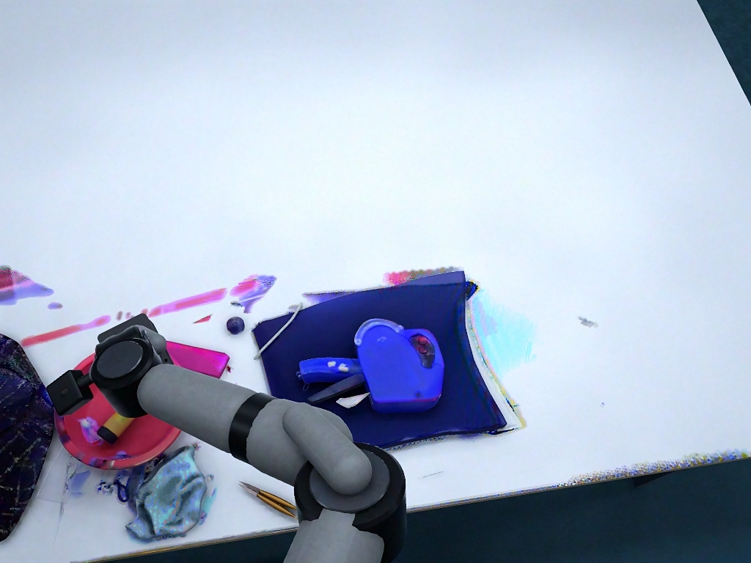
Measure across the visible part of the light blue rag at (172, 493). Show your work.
Actual size ~ 8.5 cm
Edge pixels: (142, 483), (201, 503)
Apparent size = sqrt((201 - 142)**2 + (503 - 483)**2) = 62 px
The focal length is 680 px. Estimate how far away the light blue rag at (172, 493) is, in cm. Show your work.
Distance from the camera = focal length * actual size / apparent size = 680 * 8.5 / 62 = 93.2 cm
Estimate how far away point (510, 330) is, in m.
1.119
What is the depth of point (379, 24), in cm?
140.6
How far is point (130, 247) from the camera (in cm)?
113.0
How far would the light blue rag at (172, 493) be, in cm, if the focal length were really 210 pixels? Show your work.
Distance from the camera = focal length * actual size / apparent size = 210 * 8.5 / 62 = 28.8 cm
